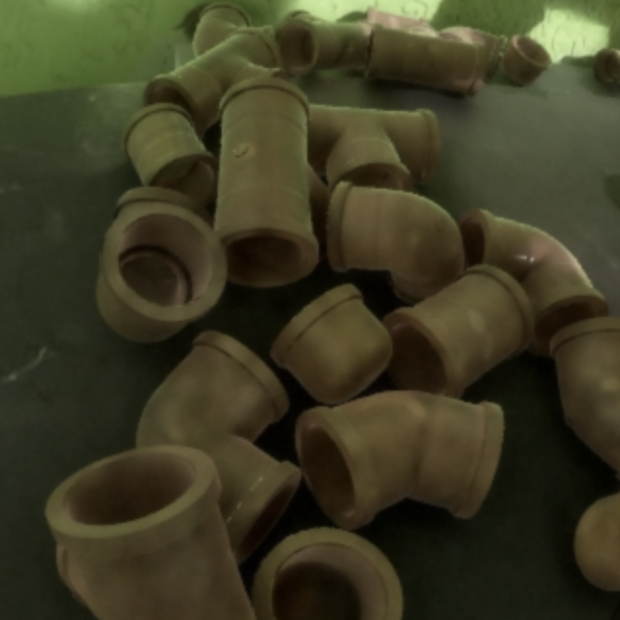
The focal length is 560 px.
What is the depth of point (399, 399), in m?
0.16
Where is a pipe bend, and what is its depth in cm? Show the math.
Location: (444, 451)
Edges: (395, 390), (406, 497)
Span in pixels = √((406 − 395)² + (497 − 390)²) = 108 px
Actual span ≈ 3.1 cm
Depth = focal length × actual span ÷ span in pixels = 560 × 3.1 ÷ 108 = 16.1 cm
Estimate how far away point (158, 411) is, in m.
0.14
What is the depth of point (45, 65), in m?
0.32
